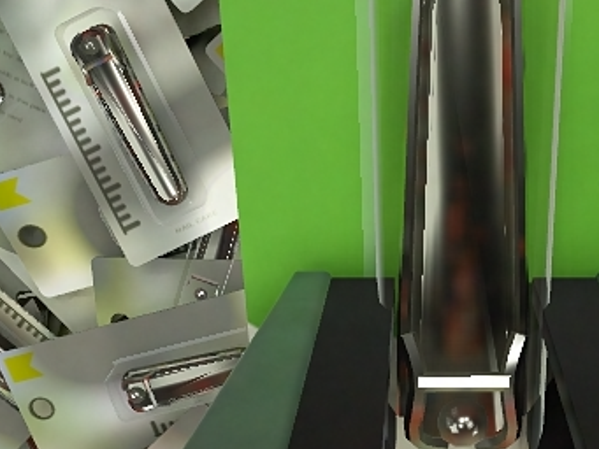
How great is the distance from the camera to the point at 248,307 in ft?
0.38

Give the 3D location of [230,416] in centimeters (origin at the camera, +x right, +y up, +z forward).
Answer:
(-0.6, -1.6, 7.7)

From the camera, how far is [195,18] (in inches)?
13.27

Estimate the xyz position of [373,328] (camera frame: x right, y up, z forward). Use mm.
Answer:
(8, -11, 95)

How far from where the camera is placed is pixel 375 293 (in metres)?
0.10

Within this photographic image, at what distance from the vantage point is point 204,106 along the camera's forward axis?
322 millimetres

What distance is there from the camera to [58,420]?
37.6 centimetres

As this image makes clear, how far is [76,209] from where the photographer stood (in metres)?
0.35

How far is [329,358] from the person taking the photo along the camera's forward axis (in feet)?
0.29

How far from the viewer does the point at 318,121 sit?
4.15 inches

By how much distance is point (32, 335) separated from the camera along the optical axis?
1.268ft
